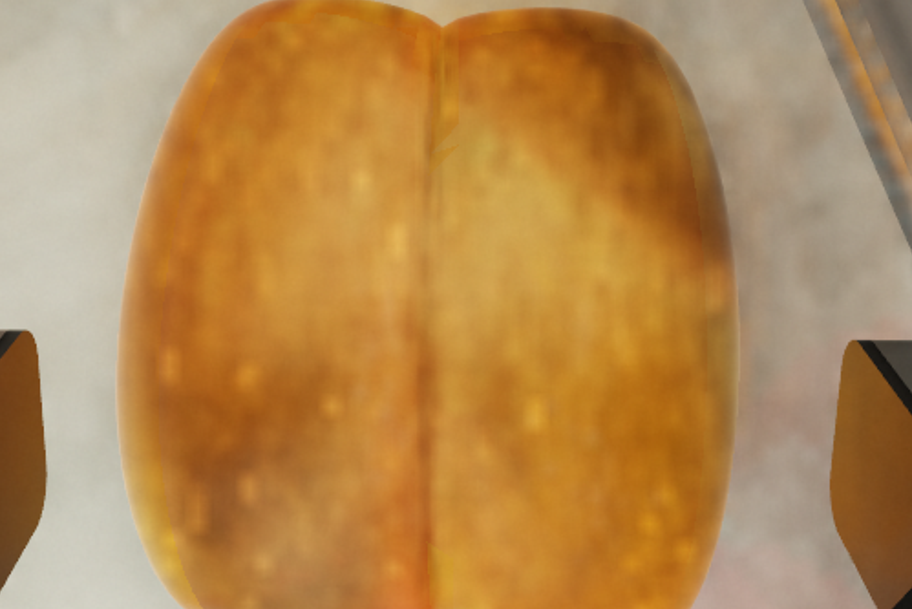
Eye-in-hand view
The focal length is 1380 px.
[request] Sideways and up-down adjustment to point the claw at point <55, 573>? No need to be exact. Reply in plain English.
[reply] Approximately 0.06 m to the left and 0.05 m down.
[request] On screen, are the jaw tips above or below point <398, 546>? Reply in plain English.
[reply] The jaw tips appear above point <398, 546> in the image.
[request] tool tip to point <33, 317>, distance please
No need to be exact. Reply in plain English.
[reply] It measures 0.08 m.
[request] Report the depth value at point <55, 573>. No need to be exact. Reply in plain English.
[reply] 0.21 m, roughly.
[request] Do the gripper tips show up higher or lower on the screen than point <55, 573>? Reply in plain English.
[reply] In the photo, the gripper tips appear higher than point <55, 573>.
